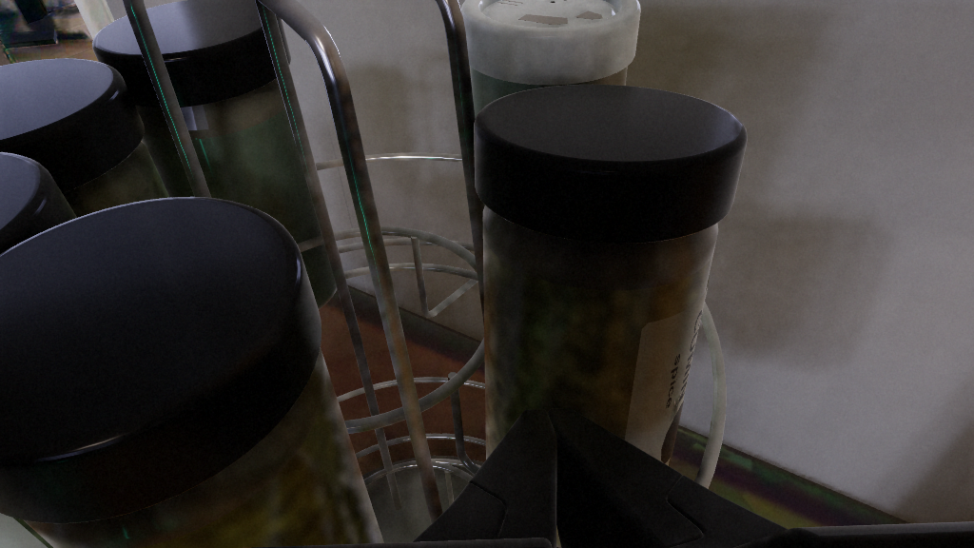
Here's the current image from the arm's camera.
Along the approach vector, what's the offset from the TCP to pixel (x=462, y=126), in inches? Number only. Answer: 0.6
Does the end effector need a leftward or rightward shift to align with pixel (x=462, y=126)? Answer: left
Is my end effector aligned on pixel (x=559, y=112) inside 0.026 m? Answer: no
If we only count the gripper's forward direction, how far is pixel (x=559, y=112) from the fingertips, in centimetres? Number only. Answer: 0.7
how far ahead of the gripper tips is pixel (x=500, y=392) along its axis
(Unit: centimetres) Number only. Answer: 1.1
